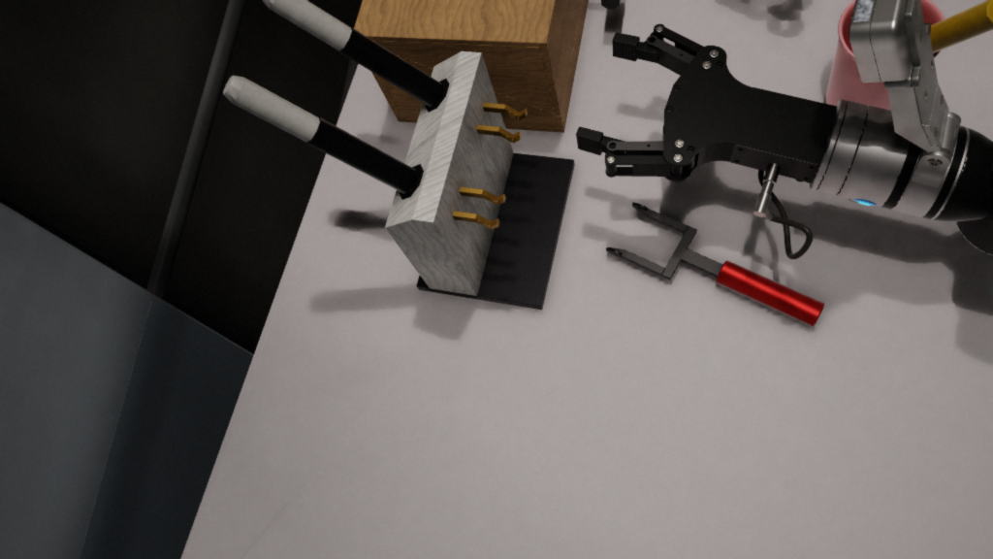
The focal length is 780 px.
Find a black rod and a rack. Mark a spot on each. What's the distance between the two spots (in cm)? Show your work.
Black rod: at (360, 148), depth ≈ 47.6 cm
Rack: at (514, 207), depth ≈ 61.9 cm
Difference across the image ≈ 9.9 cm
Depth difference = 61.9 − 47.6 = 14.3 cm
Straight-line distance = √(difference across the image² + depth difference²) = √(9.9² + 14.3²) = 17.4 cm
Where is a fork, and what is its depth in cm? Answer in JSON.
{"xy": [751, 287], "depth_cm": 55.2}
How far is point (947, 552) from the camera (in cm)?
48.4
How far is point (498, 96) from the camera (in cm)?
61.4
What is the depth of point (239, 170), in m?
1.137
